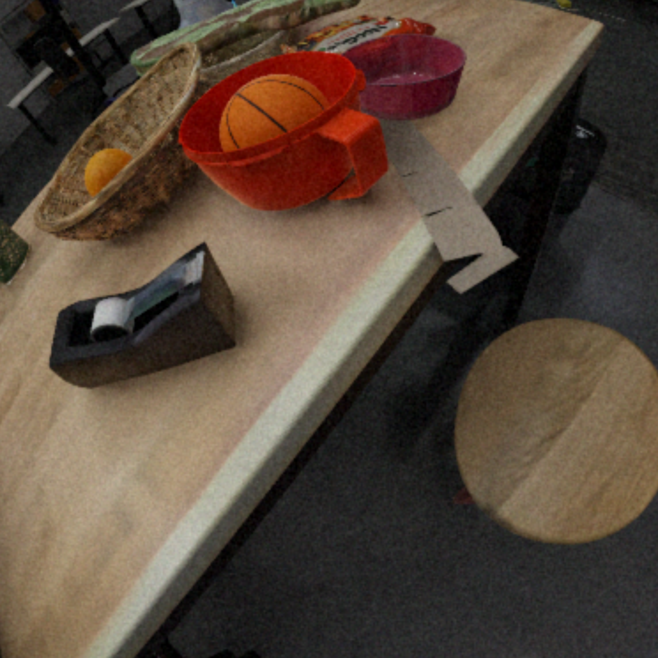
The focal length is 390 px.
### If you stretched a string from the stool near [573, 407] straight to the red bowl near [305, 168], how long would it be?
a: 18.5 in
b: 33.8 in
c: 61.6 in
a

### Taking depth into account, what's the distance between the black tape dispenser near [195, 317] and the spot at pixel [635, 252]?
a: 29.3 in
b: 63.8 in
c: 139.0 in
b

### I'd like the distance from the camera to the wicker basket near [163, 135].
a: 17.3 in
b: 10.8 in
b

